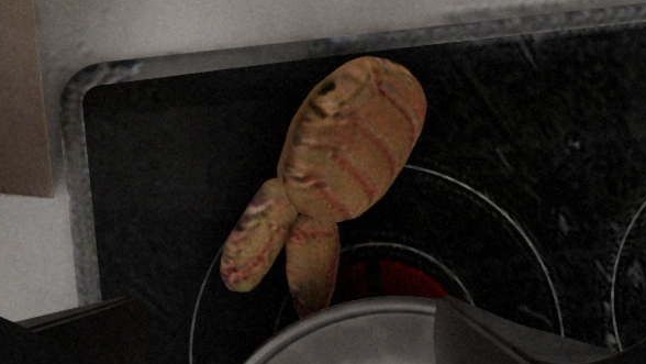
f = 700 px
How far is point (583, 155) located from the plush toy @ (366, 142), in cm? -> 6.7 centimetres
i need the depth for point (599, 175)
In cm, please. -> 20.1 centimetres
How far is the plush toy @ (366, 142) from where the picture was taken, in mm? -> 184 millimetres
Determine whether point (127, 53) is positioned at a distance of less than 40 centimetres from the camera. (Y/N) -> Y
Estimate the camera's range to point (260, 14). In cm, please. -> 21.0 centimetres
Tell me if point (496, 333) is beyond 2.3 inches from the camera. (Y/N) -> Y
